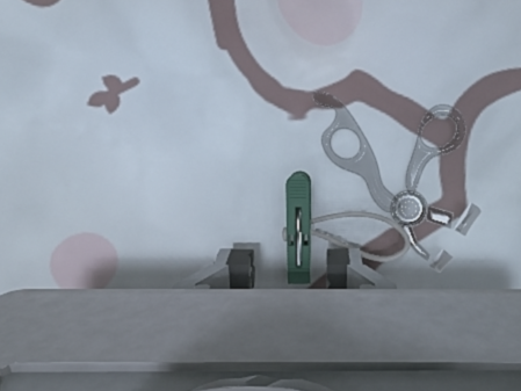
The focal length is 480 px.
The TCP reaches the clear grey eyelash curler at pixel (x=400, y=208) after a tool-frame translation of 5.0 cm right, 2.1 cm up and 1.1 cm forward.
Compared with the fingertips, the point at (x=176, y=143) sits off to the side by 5.8 cm left.
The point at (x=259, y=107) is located 7.8 cm from the end effector's fingertips.
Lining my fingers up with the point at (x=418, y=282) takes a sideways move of 6.1 cm right.
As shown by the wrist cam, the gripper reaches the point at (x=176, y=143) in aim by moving up.
